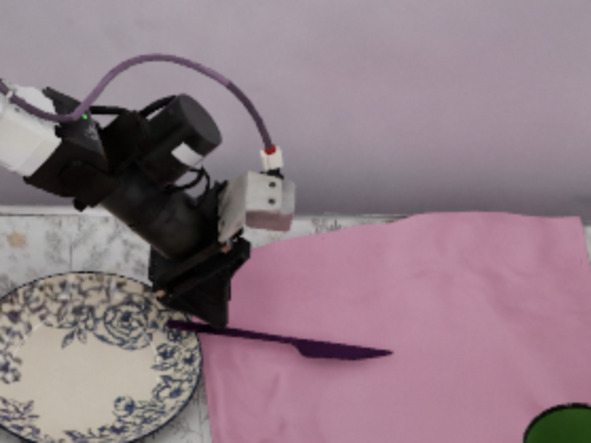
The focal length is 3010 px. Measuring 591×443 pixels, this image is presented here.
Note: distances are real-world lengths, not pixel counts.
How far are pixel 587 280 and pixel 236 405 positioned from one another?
373 millimetres

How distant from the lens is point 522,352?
9.216 ft

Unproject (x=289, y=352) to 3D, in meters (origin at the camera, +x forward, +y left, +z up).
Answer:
(2.797, 0.006, -0.122)

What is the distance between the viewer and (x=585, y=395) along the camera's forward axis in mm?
2777

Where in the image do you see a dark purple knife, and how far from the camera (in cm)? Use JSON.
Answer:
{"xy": [348, 355], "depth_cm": 279.4}

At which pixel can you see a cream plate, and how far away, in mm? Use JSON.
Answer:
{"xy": [121, 388], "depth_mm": 2756}

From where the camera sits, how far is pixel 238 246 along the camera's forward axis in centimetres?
265.7

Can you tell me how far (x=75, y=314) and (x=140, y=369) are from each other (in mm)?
92

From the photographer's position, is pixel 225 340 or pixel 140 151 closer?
pixel 140 151

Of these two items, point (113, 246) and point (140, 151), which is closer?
point (140, 151)

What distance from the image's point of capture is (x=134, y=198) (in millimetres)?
2624

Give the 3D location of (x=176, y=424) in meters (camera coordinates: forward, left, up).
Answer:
(2.739, 0.108, -0.185)

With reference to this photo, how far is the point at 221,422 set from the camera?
8.976 ft

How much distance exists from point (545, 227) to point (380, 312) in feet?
0.651

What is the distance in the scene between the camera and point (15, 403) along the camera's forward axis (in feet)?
8.984

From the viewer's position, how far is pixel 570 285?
2.874 metres

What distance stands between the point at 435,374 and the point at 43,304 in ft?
1.220

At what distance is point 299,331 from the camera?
111.01 inches
